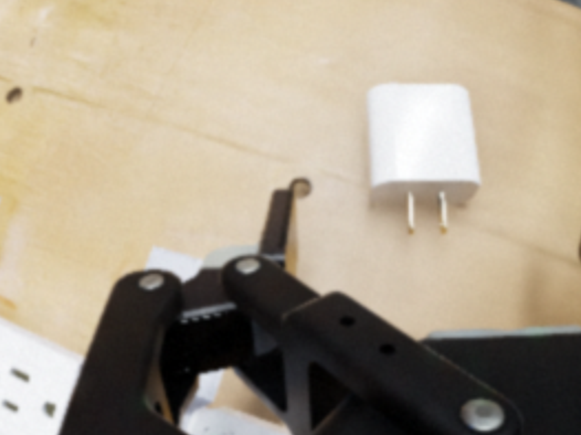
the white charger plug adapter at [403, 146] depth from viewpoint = 20.0 cm
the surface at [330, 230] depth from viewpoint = 22.1 cm
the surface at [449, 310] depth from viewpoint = 20.7 cm
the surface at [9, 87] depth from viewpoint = 25.8 cm
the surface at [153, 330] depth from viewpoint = 9.1 cm
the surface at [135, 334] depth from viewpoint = 8.9 cm
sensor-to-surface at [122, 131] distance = 24.3 cm
